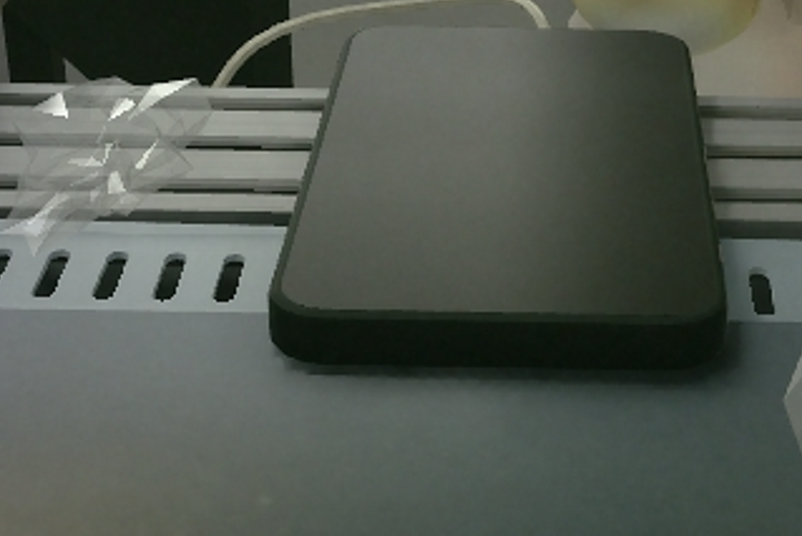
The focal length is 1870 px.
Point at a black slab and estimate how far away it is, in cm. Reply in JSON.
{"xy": [461, 177], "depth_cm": 37.2}
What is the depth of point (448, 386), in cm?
32.3
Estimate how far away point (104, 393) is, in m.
0.319
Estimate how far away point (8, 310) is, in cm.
34.3
